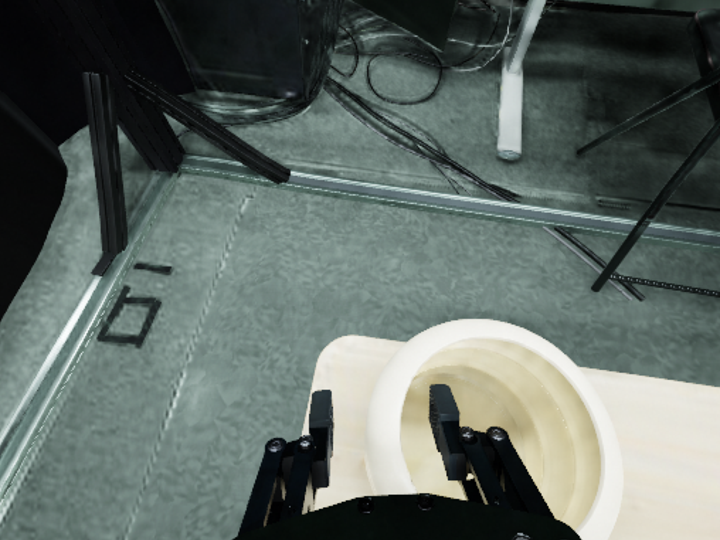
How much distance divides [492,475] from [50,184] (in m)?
1.141

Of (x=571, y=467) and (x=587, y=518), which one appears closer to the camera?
(x=587, y=518)

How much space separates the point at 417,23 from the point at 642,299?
1147mm

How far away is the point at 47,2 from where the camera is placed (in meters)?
0.693

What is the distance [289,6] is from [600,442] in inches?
43.36

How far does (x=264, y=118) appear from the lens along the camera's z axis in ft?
3.970

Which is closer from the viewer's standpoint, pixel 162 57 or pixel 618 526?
pixel 618 526

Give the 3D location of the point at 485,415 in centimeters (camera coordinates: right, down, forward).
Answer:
(7.9, 9.1, 24.1)

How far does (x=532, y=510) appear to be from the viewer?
0.347 feet

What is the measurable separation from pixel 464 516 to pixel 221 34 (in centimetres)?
124.1

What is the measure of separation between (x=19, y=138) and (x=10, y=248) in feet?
0.817

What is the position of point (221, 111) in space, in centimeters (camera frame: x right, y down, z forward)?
(-43.6, -50.1, 121.8)

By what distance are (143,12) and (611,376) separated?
131.1cm

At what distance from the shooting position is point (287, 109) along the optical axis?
1227 millimetres

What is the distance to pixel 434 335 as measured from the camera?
170 millimetres

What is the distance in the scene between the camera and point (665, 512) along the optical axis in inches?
8.65

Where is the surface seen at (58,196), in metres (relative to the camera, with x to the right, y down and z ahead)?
(-0.730, -0.178, 0.936)

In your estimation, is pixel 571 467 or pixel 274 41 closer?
pixel 571 467

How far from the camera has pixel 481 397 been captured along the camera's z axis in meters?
0.246

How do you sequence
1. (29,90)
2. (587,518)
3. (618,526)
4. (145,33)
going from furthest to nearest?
(145,33)
(29,90)
(618,526)
(587,518)

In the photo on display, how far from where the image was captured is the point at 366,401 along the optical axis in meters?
0.249

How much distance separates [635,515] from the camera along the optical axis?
0.219 m

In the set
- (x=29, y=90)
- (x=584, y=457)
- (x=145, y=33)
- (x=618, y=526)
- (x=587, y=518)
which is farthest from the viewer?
(x=145, y=33)
